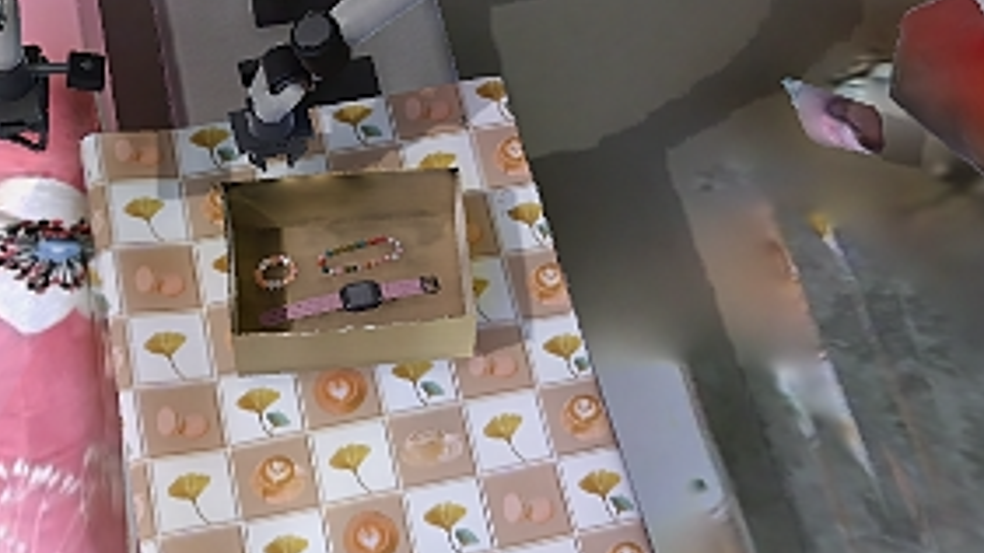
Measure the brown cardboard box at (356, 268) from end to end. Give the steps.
Real size ≈ 32.3 cm
Edges: (228, 279), (468, 259)
Size in pixels = √((468 - 228)² + (279 - 259)²) = 241 px
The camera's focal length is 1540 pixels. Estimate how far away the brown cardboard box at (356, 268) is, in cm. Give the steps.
Depth = focal length × real size / size in pixels = 1540 × 32.3 / 241 = 206.4 cm
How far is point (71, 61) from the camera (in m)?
1.752
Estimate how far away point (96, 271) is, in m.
2.037
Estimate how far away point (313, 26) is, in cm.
188.3
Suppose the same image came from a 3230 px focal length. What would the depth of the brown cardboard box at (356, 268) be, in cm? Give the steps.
Depth = focal length × real size / size in pixels = 3230 × 32.3 / 241 = 432.9 cm
